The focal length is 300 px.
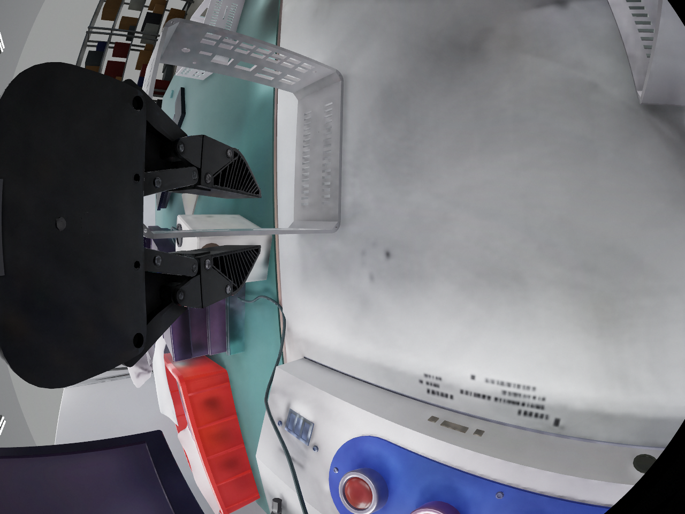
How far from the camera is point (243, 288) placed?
0.343 m

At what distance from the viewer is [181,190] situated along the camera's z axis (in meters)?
0.124

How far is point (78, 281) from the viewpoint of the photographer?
0.051 m

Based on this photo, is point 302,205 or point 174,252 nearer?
point 174,252

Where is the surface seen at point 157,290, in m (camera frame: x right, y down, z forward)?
(-0.076, 0.014, 0.108)

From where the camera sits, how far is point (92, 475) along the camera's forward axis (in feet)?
0.395

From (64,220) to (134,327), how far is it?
37 mm

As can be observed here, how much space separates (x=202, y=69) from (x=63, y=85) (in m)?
0.182

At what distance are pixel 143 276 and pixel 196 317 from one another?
277mm

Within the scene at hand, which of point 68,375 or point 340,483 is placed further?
point 340,483

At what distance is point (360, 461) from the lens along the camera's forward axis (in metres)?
0.159

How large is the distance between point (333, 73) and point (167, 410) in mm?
599

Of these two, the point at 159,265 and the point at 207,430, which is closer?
the point at 159,265

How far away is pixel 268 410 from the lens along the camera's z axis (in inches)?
8.42

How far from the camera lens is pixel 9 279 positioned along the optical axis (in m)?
0.032

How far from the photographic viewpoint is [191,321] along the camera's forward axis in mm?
316

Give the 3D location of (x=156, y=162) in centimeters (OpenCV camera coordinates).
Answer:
(-7.5, -3.8, 10.3)

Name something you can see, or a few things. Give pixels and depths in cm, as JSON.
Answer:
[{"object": "white curved strip", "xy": [159, 355], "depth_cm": 43.7}, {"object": "dark purple slab", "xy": [193, 317], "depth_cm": 31.7}, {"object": "slotted metal housing", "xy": [322, 91], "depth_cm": 22.3}]
